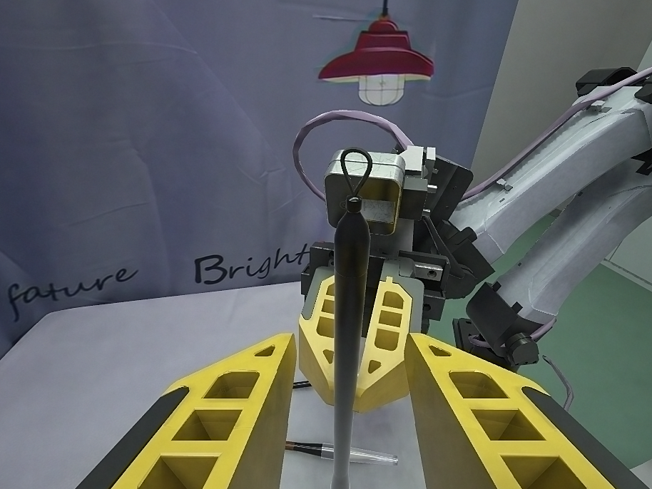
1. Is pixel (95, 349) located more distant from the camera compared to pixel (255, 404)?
Yes
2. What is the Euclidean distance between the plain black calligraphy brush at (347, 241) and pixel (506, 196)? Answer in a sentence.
A string stretched from the plain black calligraphy brush at (347, 241) to pixel (506, 196) would measure 24.4 centimetres.
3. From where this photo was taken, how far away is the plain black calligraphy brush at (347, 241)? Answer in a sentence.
In this image, the depth of the plain black calligraphy brush at (347, 241) is roughly 6.7 centimetres.
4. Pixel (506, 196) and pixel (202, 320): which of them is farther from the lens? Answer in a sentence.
Between pixel (506, 196) and pixel (202, 320), the more distant from the lens is pixel (202, 320).
